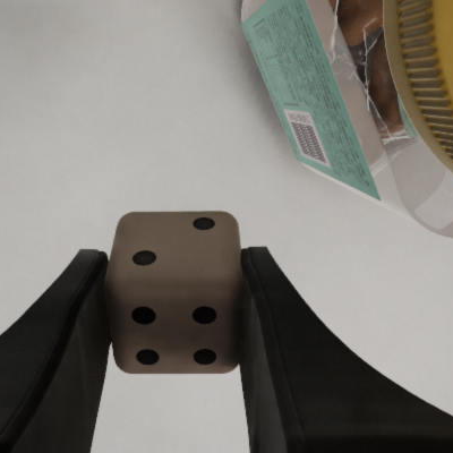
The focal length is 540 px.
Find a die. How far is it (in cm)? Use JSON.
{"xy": [155, 280], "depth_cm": 11.1}
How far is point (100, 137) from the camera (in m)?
0.243
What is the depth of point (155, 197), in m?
0.251
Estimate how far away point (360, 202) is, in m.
0.257
